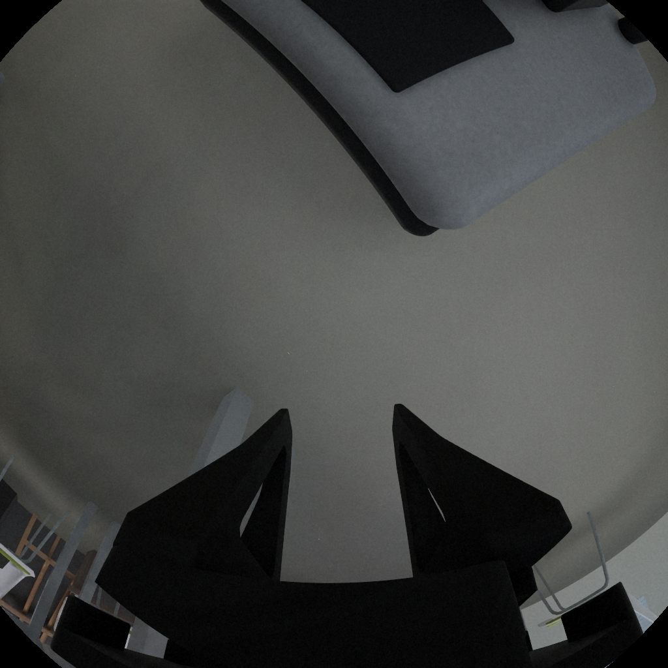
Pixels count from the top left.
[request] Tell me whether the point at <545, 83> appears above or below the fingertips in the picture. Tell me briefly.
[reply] The point at <545, 83> appears above the fingertips in the picture.
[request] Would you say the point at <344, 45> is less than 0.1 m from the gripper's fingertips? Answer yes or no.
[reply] no
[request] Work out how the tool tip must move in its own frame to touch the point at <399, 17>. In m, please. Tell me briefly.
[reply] Roughly 0.050 m to the right, 0.253 m up and 0.153 m forward.
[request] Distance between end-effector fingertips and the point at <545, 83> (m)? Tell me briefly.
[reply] Around 0.342 m, I'd say.
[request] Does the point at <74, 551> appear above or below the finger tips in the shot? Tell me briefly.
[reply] The point at <74, 551> appears below the finger tips in the shot.
